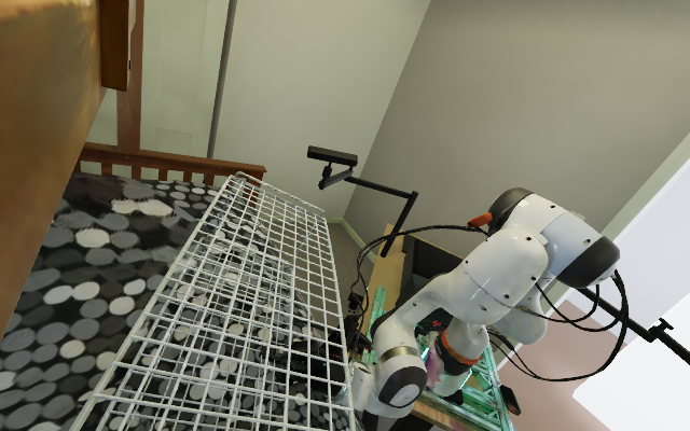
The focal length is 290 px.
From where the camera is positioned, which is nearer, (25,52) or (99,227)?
(25,52)

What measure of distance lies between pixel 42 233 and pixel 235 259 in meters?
1.01

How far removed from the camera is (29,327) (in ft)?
2.13

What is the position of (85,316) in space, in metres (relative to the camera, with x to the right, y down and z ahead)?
(-0.649, 0.252, 0.718)

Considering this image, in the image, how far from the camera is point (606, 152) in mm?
1425

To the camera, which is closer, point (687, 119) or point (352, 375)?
point (352, 375)

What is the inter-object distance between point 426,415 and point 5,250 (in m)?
1.02

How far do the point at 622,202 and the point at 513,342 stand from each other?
956 millimetres

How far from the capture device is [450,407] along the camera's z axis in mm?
863

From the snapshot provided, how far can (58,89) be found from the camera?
13.6 centimetres

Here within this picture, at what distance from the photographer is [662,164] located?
1262 mm

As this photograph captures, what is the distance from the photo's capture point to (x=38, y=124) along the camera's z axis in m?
0.11

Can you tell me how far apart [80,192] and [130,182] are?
0.637ft

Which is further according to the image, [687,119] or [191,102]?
[191,102]

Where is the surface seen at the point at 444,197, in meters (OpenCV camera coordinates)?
(0.755, -0.135, 2.170)

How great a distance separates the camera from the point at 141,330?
742 millimetres

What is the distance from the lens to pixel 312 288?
2180 millimetres
